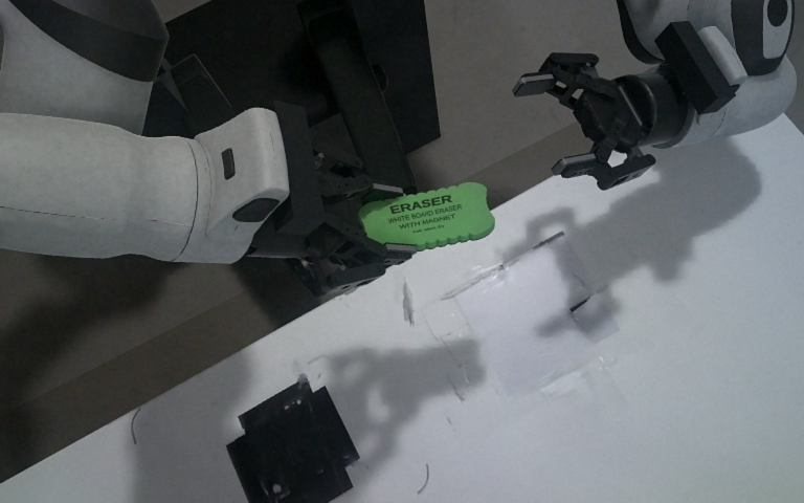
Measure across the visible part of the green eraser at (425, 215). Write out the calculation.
Physical span: about 5.5 cm
Endpoints: (420, 192), (432, 249)
Apparent span = sqrt((432 - 420)^2 + (249 - 192)^2) = 58 px
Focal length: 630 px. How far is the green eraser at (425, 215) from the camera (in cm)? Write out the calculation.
Distance from the camera = focal length * physical span / apparent span = 630 * 5.5 / 58 = 59.7 cm
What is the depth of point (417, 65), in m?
1.39
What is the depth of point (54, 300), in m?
1.74
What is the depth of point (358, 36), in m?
1.20
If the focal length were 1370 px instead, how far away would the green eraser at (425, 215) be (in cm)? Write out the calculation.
Distance from the camera = focal length * physical span / apparent span = 1370 * 5.5 / 58 = 129.9 cm
